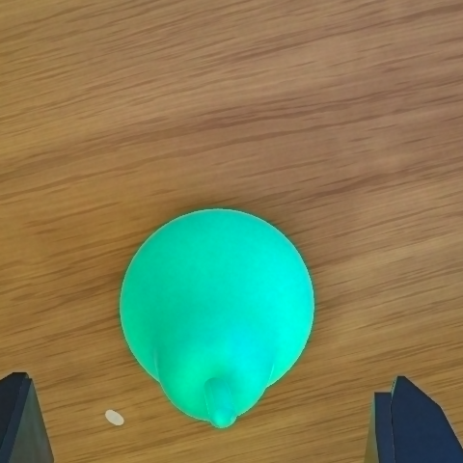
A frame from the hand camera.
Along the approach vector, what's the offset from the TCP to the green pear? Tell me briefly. 1.1cm in the pointing direction.
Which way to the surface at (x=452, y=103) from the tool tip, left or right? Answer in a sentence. I'm going with right.
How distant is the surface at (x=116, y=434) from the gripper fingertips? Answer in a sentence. Distance is 7.5cm.
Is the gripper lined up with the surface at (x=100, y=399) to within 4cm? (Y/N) N
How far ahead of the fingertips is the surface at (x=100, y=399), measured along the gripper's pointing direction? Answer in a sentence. That'd be 4.2cm.
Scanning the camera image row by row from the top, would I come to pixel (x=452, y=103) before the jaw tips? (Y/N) Y.
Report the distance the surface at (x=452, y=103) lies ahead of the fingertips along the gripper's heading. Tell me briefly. Close to 6.9cm.
